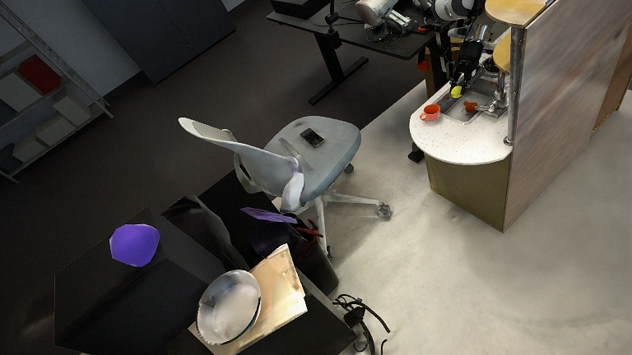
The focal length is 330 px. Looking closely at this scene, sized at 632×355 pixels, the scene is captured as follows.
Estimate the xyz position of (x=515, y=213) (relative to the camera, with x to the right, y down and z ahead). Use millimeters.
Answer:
(850, 152, 1390)

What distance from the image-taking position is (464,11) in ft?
3.39

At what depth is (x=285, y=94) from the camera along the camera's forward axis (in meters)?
2.76

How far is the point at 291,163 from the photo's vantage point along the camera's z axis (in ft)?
4.01

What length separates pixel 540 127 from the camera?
1074 millimetres

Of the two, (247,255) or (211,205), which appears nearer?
(247,255)

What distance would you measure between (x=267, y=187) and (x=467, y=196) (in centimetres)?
89.5

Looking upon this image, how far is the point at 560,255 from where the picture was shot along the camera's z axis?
1.30m

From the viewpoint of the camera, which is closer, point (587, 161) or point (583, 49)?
point (583, 49)

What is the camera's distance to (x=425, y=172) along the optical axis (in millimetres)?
1777

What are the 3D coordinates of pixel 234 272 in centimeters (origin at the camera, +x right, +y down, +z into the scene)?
(-26.5, 31.1, 106.7)

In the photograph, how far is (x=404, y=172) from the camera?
1825 millimetres

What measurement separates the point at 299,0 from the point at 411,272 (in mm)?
1561

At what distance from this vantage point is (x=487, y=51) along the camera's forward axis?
3.750 ft

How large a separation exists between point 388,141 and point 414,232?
25.66 inches

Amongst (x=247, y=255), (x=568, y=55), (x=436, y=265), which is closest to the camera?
(x=568, y=55)

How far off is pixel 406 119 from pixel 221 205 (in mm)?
1336
